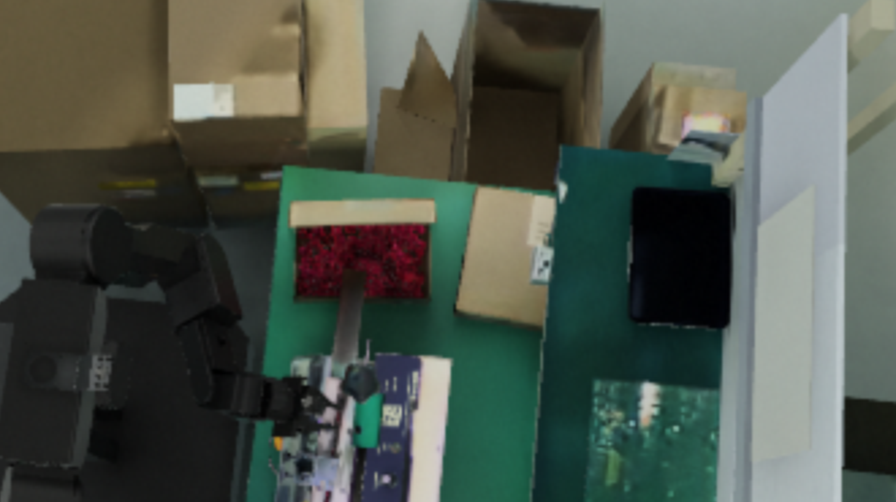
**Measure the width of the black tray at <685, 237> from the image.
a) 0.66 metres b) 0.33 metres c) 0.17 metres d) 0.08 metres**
c

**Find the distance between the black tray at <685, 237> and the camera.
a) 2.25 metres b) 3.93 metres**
a

